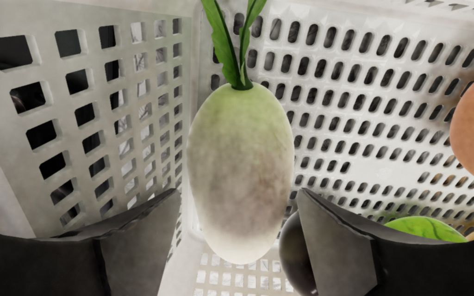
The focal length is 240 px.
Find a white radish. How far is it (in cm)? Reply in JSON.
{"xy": [257, 148], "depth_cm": 10.4}
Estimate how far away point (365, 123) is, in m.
0.160
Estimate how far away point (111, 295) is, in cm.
7.5
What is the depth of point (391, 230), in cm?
7.9
